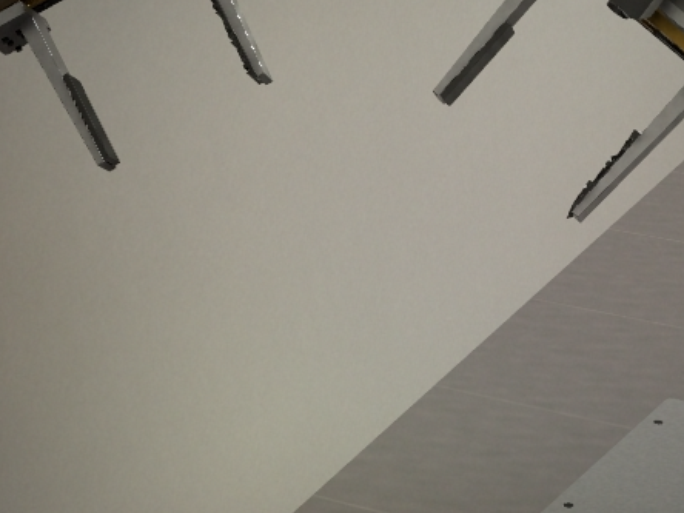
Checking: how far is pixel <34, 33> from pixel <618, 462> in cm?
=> 96.6cm
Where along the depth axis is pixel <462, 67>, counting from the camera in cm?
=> 86.6cm
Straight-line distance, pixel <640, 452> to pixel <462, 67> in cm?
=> 95.2cm
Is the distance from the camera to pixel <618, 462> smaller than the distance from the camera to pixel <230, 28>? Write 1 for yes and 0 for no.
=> 0
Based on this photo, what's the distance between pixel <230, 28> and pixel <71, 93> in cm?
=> 8.4cm
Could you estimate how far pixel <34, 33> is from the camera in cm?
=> 90.7cm
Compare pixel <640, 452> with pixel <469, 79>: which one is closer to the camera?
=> pixel <469, 79>
